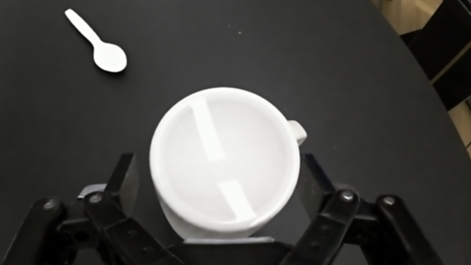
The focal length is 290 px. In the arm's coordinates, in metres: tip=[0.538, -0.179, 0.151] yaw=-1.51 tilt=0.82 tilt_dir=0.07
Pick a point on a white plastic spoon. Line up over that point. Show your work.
White plastic spoon: at (111, 60)
Spot straight below the gripper: (210, 190)
Offset right in the picture ≈ -0.107 m
Offset up in the picture ≈ 0.137 m
Picture right, in the arm's axes = (cos(yaw), sin(yaw)) = (cos(-1.51), sin(-1.51)) = (0.061, -0.998)
Picture up, in the arm's axes = (-sin(yaw), cos(yaw)) = (0.998, 0.061)
Move = offset right × picture right + offset up × picture up = -0.107 × (0.061, -0.998) + 0.137 × (0.998, 0.061) = (0.130, 0.115) m
New position = tip + move = (0.538, -0.179) + (0.130, 0.115) = (0.668, -0.064) m
Length of the move = √(0.130² + 0.115²) = 0.174 m
Lined up before the move (within 0.02 m)? 0.174 ≥ 0.02, so no
